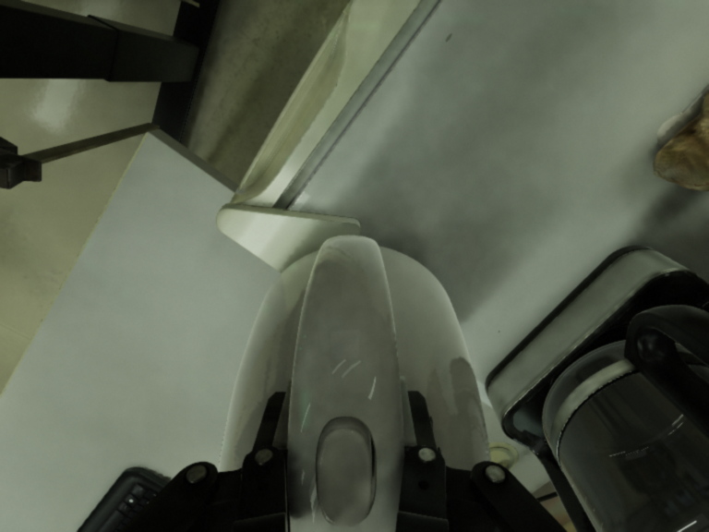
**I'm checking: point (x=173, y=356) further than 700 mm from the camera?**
no

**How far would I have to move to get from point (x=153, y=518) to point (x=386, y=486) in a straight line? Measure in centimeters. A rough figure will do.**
6 cm

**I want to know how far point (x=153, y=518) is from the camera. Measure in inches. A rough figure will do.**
4 in

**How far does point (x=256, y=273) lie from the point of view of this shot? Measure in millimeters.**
493 mm

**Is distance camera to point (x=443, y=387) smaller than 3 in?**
no

